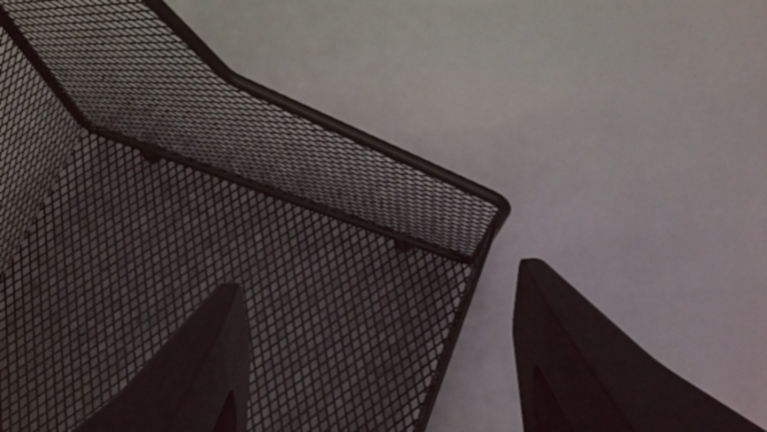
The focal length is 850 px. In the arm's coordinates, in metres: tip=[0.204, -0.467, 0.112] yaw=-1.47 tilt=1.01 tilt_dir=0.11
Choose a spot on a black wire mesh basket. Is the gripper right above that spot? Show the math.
Black wire mesh basket: at (374, 144)
Spot straight below the gripper: below the image
Error right in the image ≈ 0.000 m
Error up in the image ≈ 0.075 m
Image right, in the arm's axes = (cos(yaw), sin(yaw)) = (cos(-1.47), sin(-1.47)) = (0.101, -0.995)
Image up, in the arm's axes = (-sin(yaw), cos(yaw)) = (0.995, 0.101)
Move = error right × image right + error up × image up = 0.000 × (0.101, -0.995) + 0.075 × (0.995, 0.101) = (0.075, 0.008) m
Target = tip + move = (0.204, -0.467) + (0.075, 0.008) = (0.279, -0.459) m
Length of the move = √(0.075² + 0.008²) = 0.075 m
Lined up (within 0.02 m)? 0.075 ≥ 0.02, so no
